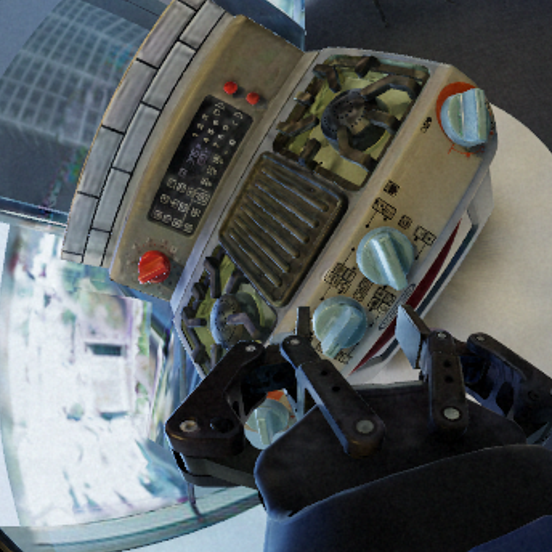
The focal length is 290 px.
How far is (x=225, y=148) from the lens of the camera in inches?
11.64

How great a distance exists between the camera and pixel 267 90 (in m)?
0.272

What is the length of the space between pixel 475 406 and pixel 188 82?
361 millimetres

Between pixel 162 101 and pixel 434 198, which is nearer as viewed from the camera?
pixel 434 198

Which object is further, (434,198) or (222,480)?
(434,198)

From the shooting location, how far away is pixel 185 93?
0.261 m

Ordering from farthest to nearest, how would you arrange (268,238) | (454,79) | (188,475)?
1. (268,238)
2. (454,79)
3. (188,475)

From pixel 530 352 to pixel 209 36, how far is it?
640 mm

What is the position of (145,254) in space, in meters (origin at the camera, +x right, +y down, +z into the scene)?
(-0.160, -0.024, 0.328)

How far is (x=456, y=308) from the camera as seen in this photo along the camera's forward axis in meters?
0.437

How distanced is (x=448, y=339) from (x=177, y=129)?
0.308 meters

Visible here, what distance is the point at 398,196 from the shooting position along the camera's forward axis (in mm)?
180

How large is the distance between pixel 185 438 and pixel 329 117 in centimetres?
25.0

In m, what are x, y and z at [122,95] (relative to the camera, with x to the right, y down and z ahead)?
(-0.167, -0.185, 0.232)

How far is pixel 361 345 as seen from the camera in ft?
0.722

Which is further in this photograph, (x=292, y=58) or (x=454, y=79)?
(x=292, y=58)

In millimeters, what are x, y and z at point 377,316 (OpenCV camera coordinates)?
(78, 32, 210)

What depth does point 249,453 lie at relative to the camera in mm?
73

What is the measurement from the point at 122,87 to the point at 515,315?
0.634 m

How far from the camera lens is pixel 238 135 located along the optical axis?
29.2cm

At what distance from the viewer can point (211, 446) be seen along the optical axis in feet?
0.228

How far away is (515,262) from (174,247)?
1.739 feet

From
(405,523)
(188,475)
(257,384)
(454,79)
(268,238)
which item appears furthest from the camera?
(268,238)
